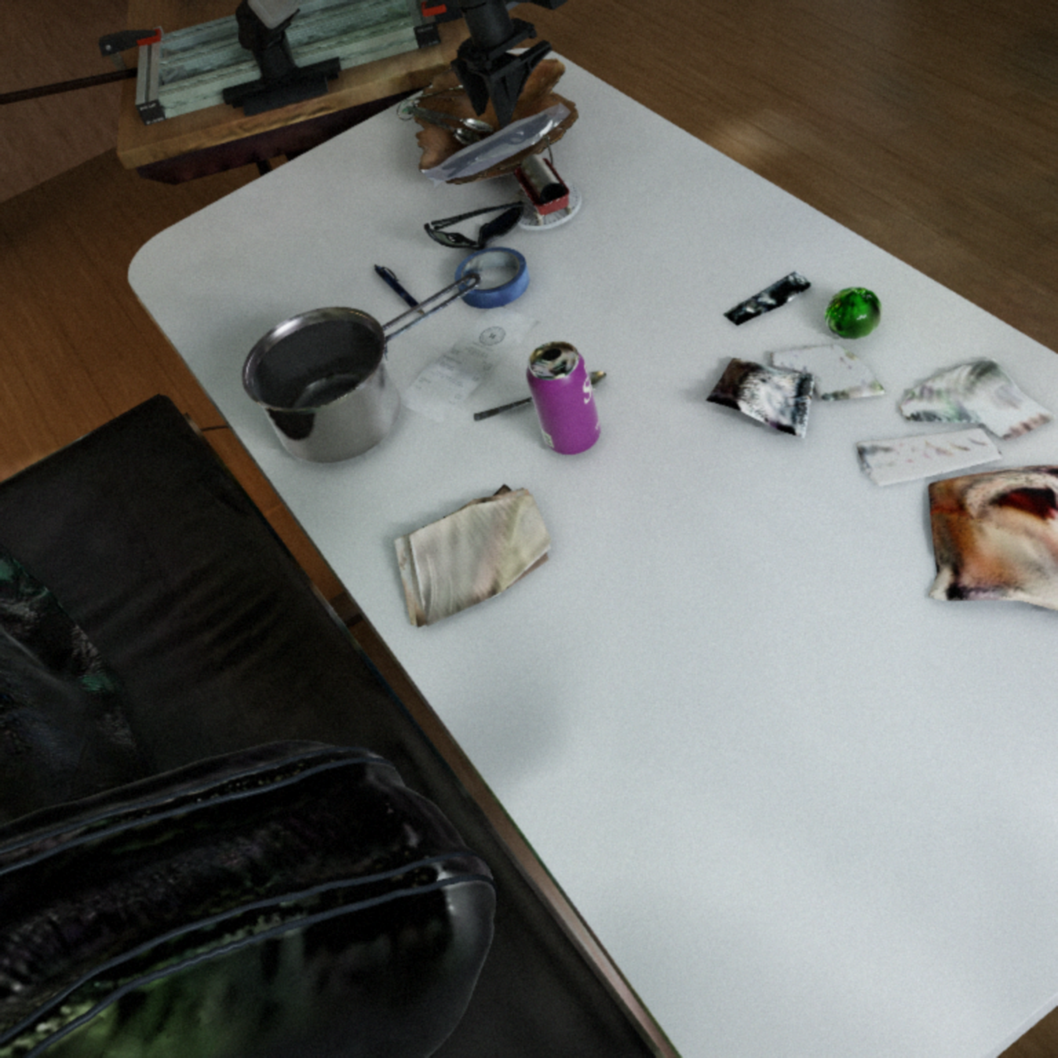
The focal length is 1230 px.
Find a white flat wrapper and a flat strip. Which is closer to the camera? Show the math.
White flat wrapper: at (996, 412), depth ≈ 127.8 cm
Flat strip: at (734, 316), depth ≈ 146.2 cm
Depths: 127.8 < 146.2
Answer: white flat wrapper
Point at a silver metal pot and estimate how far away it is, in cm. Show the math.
Location: (334, 385)
Edge pixels: (357, 308), (386, 436)
Apparent size = √((386 - 357)² + (436 - 308)²) = 131 px
True size ≈ 15.6 cm
Depth = focal length × true size / apparent size = 1230 × 15.6 / 131 = 146.5 cm
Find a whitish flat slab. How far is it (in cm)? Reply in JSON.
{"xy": [838, 372], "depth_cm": 136.2}
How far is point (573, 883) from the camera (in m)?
1.059
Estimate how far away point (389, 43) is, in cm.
201.3
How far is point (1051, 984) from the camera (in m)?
0.929
